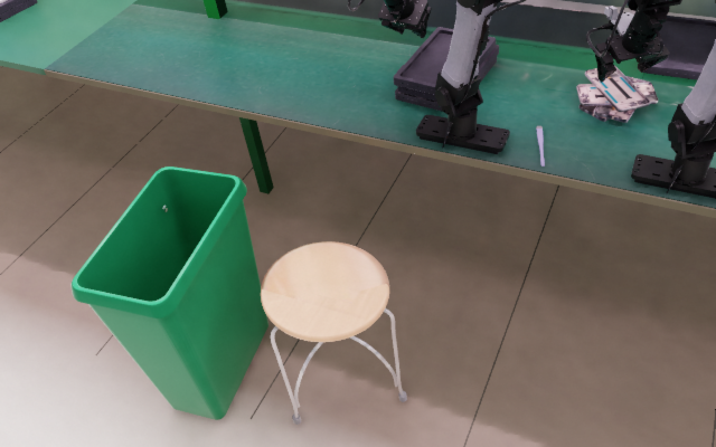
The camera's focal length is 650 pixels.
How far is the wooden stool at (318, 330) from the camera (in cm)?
154.2
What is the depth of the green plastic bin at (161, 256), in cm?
164.8
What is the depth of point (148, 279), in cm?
170.9
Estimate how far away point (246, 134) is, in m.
2.308
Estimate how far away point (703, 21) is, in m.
1.649
